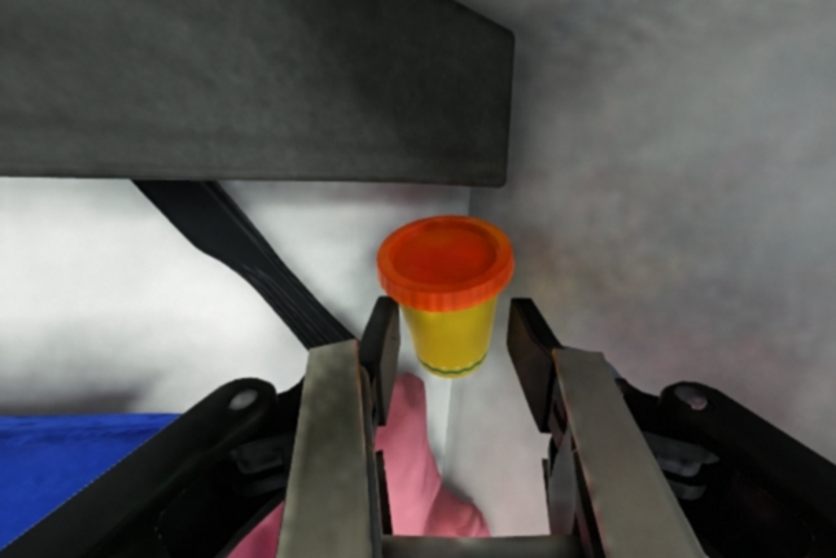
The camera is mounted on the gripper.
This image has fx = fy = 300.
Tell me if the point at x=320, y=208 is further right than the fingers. Nope
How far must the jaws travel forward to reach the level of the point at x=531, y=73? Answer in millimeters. 25 mm
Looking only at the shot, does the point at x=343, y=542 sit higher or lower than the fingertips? Lower
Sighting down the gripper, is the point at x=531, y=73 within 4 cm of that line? Nope
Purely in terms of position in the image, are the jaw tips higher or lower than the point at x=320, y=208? Lower
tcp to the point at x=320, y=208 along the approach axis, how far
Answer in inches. 0.3 in
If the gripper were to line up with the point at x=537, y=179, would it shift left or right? Right
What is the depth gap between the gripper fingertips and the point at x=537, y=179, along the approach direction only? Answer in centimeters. 1.8 cm
